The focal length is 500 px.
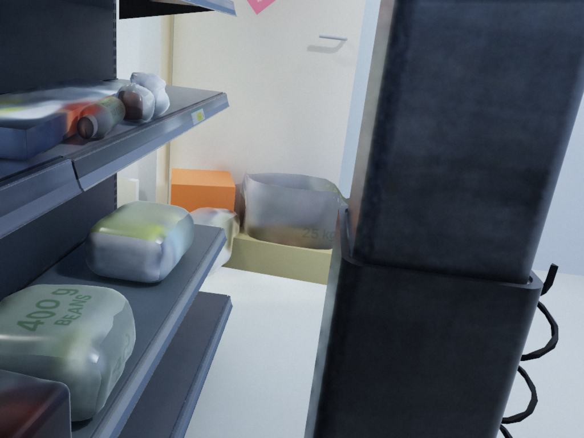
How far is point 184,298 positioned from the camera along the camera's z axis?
3.589ft

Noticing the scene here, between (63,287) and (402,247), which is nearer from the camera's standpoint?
(402,247)

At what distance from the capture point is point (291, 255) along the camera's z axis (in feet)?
7.014

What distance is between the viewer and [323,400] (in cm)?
43.8

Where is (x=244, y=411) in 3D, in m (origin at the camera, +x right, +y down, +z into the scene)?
(-0.128, 0.523, 1.367)

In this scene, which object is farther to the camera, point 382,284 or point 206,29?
point 206,29

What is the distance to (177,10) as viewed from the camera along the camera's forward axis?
1321 millimetres

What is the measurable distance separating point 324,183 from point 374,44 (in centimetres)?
191.0

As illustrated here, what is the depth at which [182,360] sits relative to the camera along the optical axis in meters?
1.240

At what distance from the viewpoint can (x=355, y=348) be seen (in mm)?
411

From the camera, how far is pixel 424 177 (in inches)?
14.59

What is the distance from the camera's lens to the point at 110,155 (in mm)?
635

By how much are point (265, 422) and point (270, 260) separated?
90.3 centimetres

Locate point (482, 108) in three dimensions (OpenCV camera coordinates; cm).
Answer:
(13.3, -7.7, 35.2)

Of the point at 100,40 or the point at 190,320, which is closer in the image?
the point at 100,40

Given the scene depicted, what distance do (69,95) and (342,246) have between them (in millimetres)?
535

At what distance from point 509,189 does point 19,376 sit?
22.88 inches
